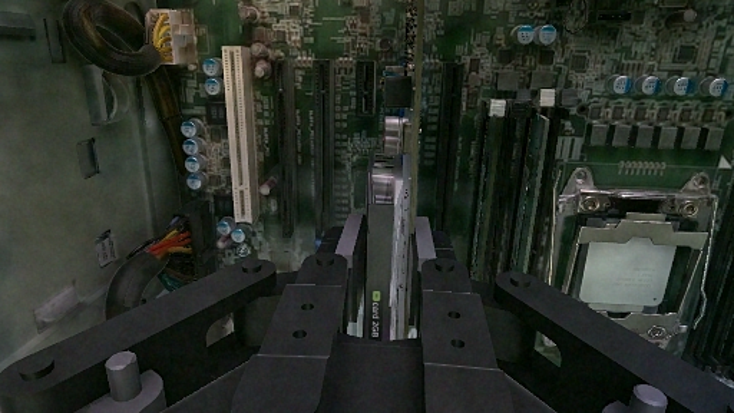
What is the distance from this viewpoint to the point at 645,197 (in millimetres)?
211

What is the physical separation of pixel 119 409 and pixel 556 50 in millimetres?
210

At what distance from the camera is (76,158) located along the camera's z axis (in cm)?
16.7

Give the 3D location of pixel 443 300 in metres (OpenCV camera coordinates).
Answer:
(0.016, 0.019, 0.091)

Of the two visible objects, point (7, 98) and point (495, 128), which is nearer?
point (7, 98)

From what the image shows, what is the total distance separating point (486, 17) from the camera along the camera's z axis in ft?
0.66

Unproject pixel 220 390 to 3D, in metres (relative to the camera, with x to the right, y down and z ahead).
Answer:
(-0.025, 0.031, 0.074)

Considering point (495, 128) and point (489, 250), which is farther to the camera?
point (489, 250)

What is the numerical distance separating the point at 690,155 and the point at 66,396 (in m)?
0.25

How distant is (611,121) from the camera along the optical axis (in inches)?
8.27

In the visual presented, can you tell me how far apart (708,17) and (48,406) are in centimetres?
26.2

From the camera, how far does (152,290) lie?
221mm

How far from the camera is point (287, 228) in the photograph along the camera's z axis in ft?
0.75

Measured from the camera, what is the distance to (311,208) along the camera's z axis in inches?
9.28

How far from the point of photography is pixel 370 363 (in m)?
0.08

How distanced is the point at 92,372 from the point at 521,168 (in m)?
0.19

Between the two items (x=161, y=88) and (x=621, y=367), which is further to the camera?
(x=161, y=88)
